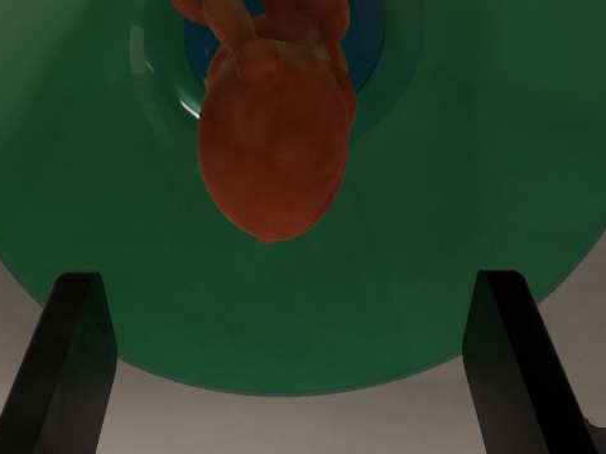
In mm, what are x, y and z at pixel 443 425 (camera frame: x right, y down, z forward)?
(72, 102, 353)

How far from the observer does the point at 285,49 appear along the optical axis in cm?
15.2

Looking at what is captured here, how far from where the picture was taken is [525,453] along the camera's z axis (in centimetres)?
8.6

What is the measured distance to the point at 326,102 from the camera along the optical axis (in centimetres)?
15.0

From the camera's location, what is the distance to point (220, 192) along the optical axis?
15.8cm

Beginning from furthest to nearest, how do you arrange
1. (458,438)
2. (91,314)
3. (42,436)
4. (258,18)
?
(458,438) > (258,18) > (91,314) > (42,436)

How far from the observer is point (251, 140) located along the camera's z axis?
146 mm

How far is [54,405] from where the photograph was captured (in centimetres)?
8.4

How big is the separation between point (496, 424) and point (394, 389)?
239 millimetres

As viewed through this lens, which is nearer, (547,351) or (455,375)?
(547,351)

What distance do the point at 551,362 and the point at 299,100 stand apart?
79mm

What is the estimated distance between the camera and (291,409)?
33.3 centimetres

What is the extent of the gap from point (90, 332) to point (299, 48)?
84 millimetres

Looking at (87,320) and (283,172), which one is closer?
(87,320)

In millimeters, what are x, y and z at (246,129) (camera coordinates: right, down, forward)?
(-12, -21, 145)

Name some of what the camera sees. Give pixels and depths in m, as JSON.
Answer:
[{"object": "orange toy", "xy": [275, 136], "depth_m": 0.145}]

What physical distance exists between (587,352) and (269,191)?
0.238 m

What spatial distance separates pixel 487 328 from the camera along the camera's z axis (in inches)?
4.00
